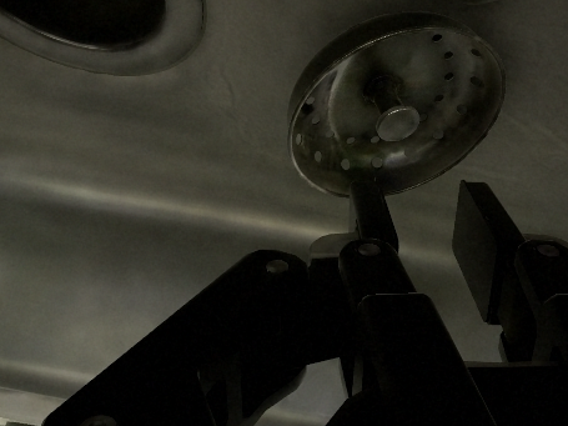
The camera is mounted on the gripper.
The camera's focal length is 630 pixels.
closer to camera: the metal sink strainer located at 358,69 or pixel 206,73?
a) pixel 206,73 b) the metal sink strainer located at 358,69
b)
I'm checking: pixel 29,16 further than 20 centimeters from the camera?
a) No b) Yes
b)
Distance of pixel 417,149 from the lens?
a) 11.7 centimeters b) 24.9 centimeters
b)
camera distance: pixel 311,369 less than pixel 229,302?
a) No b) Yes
a)
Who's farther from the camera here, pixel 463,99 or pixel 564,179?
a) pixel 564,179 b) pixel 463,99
a)
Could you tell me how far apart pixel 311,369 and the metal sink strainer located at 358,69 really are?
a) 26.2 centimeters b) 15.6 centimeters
b)
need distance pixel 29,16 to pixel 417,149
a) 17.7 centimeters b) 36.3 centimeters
a)
